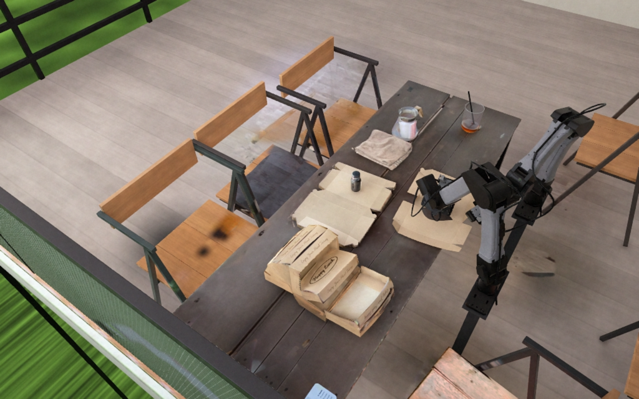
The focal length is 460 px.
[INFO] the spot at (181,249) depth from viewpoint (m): 1.97
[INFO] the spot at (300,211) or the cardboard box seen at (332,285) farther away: spot at (300,211)
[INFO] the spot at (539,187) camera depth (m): 1.64
